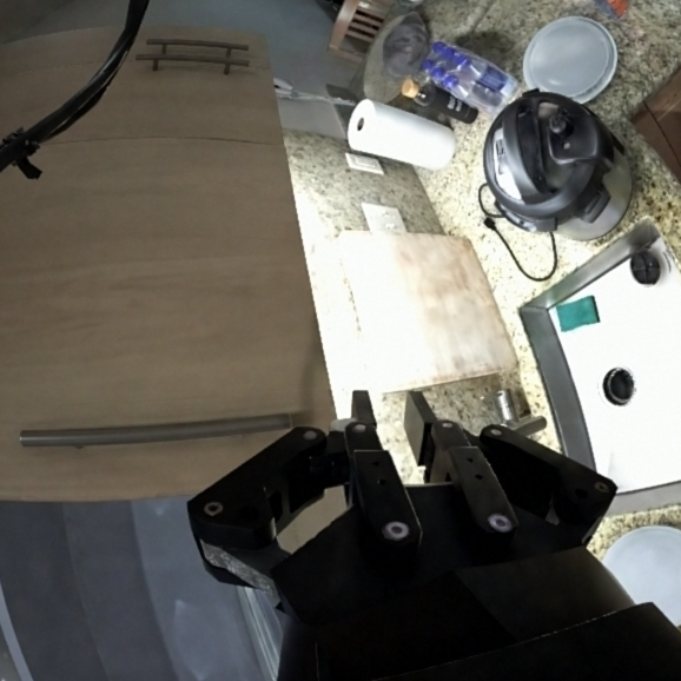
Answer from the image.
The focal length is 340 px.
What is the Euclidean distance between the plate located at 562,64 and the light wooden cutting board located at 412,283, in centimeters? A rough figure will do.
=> 66cm
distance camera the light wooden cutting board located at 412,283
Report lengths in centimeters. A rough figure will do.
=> 75cm
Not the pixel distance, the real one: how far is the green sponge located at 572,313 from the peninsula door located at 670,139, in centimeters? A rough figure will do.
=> 59cm
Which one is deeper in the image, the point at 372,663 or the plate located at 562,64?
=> the plate located at 562,64
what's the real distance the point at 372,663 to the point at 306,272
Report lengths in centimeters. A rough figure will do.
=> 33cm
